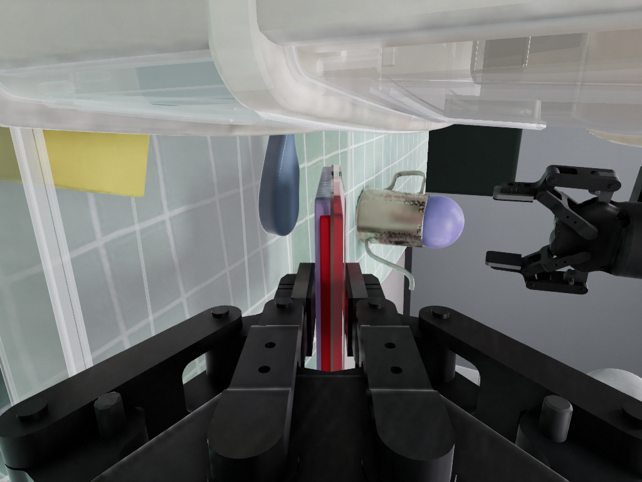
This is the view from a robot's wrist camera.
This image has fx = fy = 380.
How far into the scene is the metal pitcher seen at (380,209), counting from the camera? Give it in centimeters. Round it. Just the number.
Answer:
44
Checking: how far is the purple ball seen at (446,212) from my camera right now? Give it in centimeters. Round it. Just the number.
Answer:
42
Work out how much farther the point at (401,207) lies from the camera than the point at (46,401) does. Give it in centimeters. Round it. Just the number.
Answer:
36
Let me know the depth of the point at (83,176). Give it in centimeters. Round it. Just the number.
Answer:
10
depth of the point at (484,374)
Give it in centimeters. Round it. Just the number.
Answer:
9
